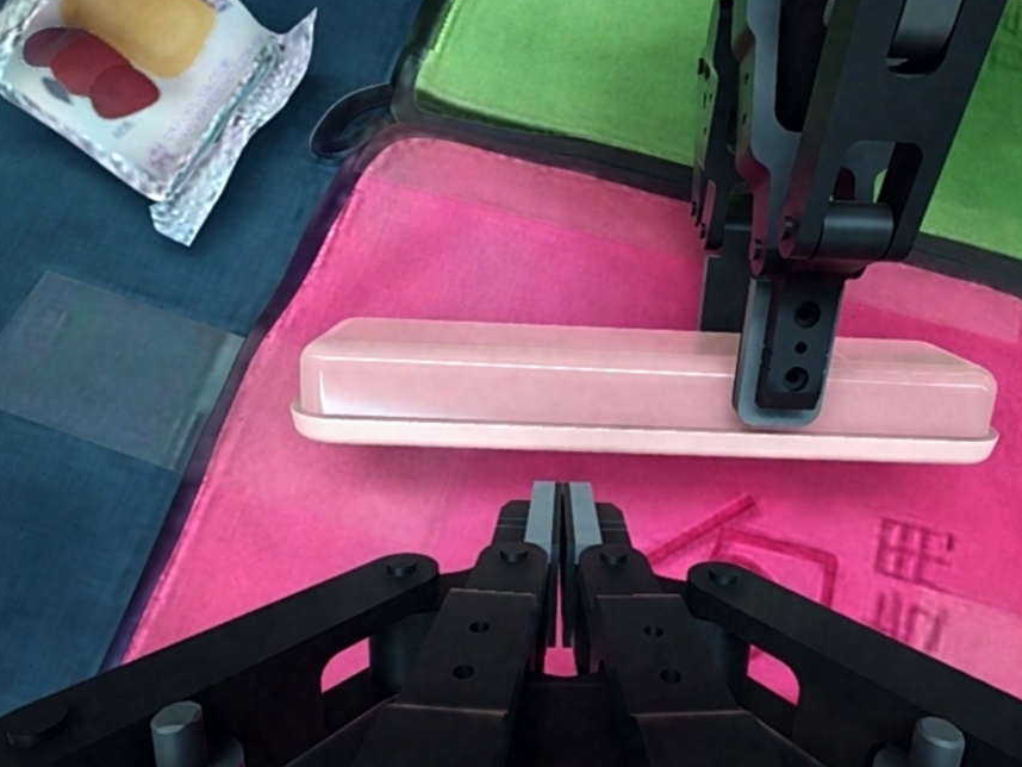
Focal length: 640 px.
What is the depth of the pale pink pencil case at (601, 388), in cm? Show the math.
Actual span ≈ 18.8 cm
Endpoints: (300, 378), (994, 402)
Span in the image = √((994 - 300)² + (402 - 378)²) = 694 px
Distance from the camera = focal length · actual span / span in the image = 640 · 18.8 / 694 = 17.3 cm
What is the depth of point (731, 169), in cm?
19.0
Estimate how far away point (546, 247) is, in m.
0.241
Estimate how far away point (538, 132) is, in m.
0.254
